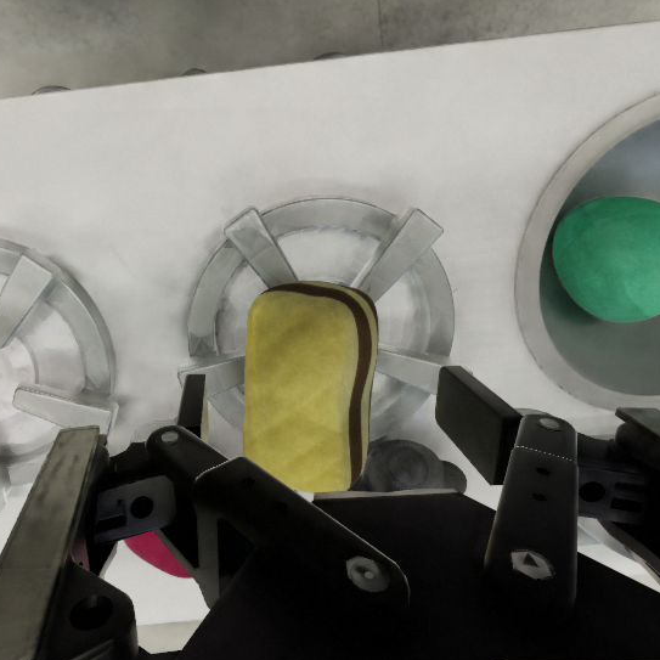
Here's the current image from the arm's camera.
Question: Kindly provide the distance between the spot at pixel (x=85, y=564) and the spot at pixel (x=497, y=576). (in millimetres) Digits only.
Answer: 73

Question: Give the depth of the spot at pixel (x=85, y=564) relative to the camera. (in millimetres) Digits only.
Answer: 85

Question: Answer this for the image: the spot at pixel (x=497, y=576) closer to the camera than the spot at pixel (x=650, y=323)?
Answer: Yes.

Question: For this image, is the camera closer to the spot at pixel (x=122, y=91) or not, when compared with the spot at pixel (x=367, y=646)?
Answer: No.

